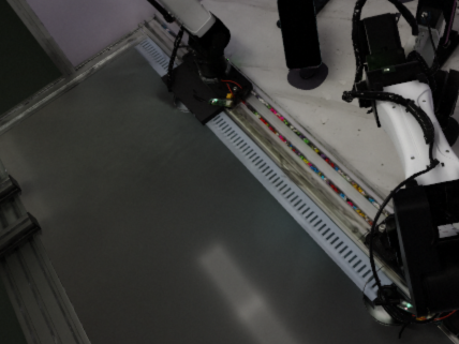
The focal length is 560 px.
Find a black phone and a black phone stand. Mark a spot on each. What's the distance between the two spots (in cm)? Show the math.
Black phone: at (300, 51), depth ≈ 110.7 cm
Black phone stand: at (449, 49), depth ≈ 111.8 cm
Difference across the image ≈ 29.8 cm
Depth difference = 111.8 - 110.7 = 1.1 cm
Total distance = √(difference across the image² + depth difference²) = √(29.8² + 1.1²) = 29.8 cm
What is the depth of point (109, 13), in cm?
135.5
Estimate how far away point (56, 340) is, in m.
0.941
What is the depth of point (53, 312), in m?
0.966
